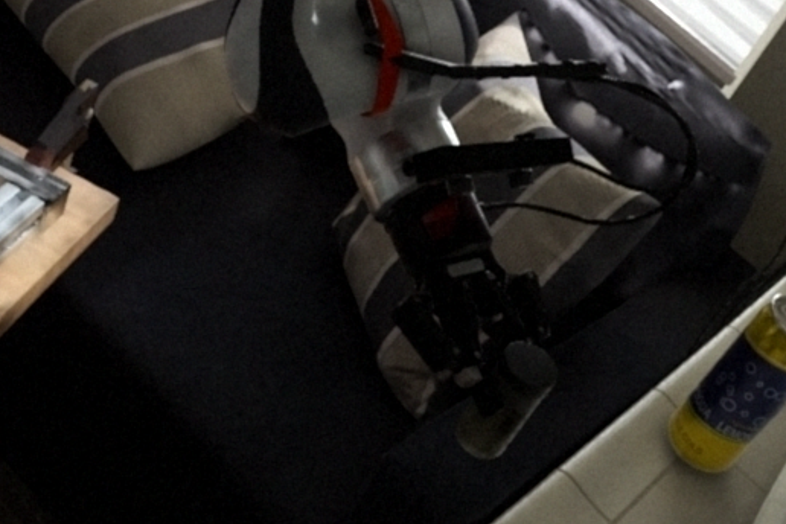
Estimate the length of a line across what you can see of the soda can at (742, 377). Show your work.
Actual span ≈ 5.8 cm
Edge pixels: (720, 357), (779, 411)
Apparent span = √((779 - 720)² + (411 - 357)²) = 80 px
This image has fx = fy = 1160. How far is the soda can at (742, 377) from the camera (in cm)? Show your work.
Distance = focal length × actual span / apparent span = 1160 × 5.8 / 80 = 84.1 cm
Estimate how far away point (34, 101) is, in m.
1.606
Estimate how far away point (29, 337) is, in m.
1.445
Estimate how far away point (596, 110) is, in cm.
168.9
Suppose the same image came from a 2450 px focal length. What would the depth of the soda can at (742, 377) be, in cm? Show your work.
Distance = focal length × actual span / apparent span = 2450 × 5.8 / 80 = 177.6 cm
